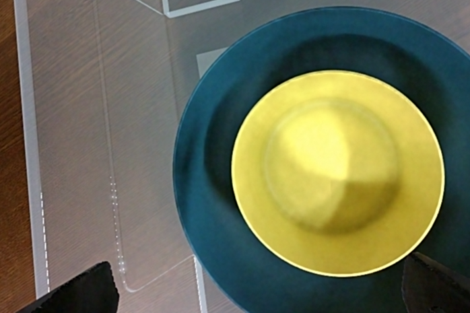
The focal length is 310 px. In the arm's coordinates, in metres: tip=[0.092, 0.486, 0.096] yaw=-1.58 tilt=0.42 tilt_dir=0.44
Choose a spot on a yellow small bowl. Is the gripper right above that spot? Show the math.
Yellow small bowl: pixel (358, 180)
Going straight down, the gripper lands at: (292, 193)
Error right in the image: about 0.047 m
Error up in the image: about 0.010 m
Image right, in the arm's axes = (cos(yaw), sin(yaw)) = (cos(-1.58), sin(-1.58)) = (-0.009, -1.000)
Image up, in the arm's axes = (-sin(yaw), cos(yaw)) = (1.000, -0.009)
Move = error right * image right + error up * image up = 0.047 * (-0.009, -1.000) + 0.010 * (1.000, -0.009) = (0.010, -0.047) m
New position = tip + move = (0.092, 0.486) + (0.010, -0.047) = (0.102, 0.439) m
Distance to move = sqrt(0.010^2 + (-0.047)^2) = 0.048 m
Lined up (within 0.02 m)? 0.048 >= 0.02, so no
